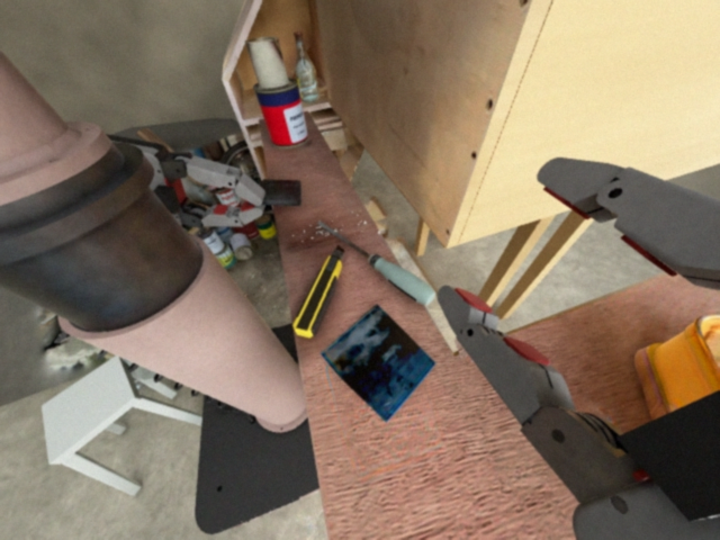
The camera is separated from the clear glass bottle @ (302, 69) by 82.4 centimetres.
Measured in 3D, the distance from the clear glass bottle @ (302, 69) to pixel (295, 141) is 39.9 centimetres.
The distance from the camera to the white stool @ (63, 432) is 61.9 centimetres.
